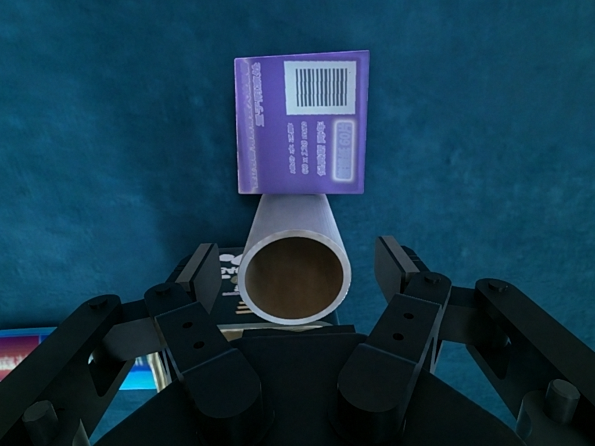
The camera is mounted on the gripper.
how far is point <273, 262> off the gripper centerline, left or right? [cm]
The left/right displacement of point <273, 262> relative to the tool tip is 1.3 centimeters to the left.

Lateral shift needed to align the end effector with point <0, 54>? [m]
The lateral move that lines the hand up with point <0, 54> is 0.171 meters to the left.

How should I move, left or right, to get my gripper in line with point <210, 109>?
The lateral correction needed for point <210, 109> is to the left.

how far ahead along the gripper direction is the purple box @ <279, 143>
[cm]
Measured along the approach axis, the fingertips are short of the purple box @ <279, 143> by 2.6 centimeters.

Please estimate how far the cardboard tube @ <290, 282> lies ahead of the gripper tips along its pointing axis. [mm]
To be level with the cardboard tube @ <290, 282>, the gripper must still advance 8 millimeters.

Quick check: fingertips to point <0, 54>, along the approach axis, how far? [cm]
Along the tool axis, point <0, 54> sits beyond the tool tip by 7.2 centimeters.

